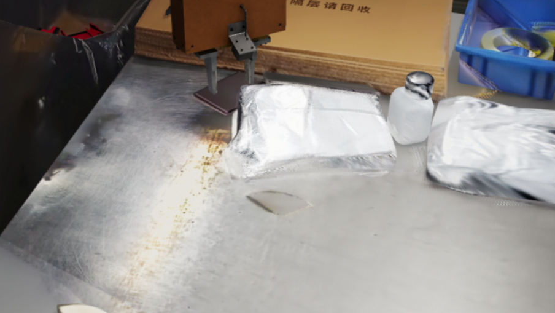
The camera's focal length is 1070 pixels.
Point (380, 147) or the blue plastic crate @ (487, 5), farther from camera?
the blue plastic crate @ (487, 5)

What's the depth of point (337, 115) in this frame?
1.56 m

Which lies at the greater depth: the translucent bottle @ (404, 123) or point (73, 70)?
point (73, 70)

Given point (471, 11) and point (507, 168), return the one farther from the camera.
point (471, 11)

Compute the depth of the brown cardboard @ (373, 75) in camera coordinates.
1.67 m

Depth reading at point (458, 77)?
1.72 m

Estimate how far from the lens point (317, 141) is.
1.51 m

